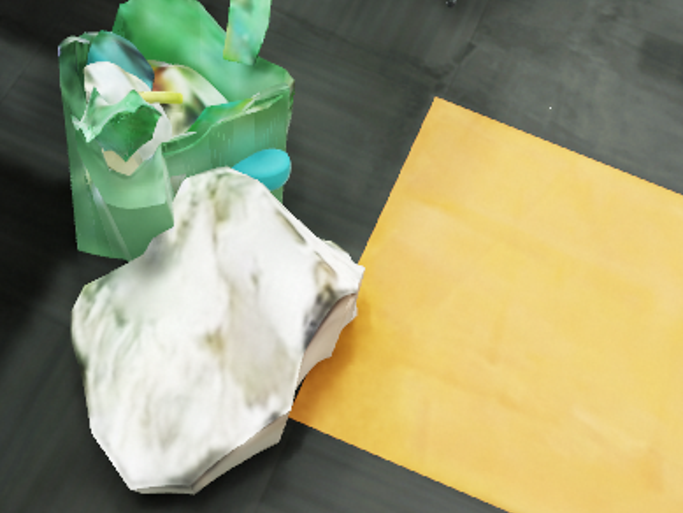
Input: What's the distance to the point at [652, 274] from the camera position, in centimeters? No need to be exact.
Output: around 144cm
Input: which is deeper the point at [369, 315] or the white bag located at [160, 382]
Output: the point at [369, 315]
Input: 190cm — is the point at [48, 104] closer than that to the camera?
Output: yes
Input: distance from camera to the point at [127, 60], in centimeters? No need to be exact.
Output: around 120cm
